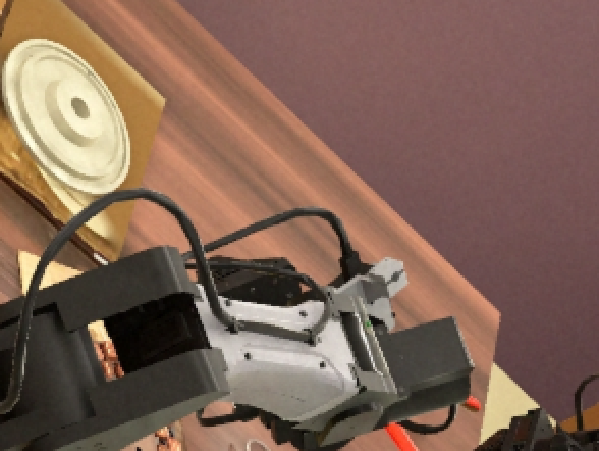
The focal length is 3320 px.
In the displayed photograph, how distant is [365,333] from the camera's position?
6.743 ft

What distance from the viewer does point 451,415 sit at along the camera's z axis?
2.155 m

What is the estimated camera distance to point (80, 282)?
6.100 ft

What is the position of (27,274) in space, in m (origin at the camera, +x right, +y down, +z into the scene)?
(-0.204, 0.037, 2.491)

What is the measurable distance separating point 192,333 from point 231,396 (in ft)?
0.292

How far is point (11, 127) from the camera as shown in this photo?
8.383 ft

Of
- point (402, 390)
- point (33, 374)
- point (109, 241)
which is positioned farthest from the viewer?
point (109, 241)

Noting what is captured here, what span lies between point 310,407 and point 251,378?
95 millimetres

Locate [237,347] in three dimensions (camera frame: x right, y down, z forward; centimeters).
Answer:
(-3.5, 7.0, 189.4)

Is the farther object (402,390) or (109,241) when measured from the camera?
(109,241)

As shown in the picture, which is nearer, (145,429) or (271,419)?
(145,429)

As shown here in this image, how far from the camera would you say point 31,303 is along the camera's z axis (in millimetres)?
1747

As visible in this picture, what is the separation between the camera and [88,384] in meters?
1.853

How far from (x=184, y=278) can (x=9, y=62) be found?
745 millimetres

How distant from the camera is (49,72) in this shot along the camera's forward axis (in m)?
2.608

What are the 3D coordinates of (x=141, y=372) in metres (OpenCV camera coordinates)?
(-0.088, 0.082, 1.843)

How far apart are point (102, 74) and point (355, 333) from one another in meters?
0.687

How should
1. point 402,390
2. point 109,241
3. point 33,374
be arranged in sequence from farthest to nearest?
point 109,241 → point 402,390 → point 33,374

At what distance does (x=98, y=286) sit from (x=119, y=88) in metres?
0.845

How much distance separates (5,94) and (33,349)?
0.732m

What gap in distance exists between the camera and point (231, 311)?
6.275 feet

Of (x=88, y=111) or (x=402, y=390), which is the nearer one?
(x=402, y=390)

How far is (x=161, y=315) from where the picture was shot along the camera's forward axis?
74.10 inches
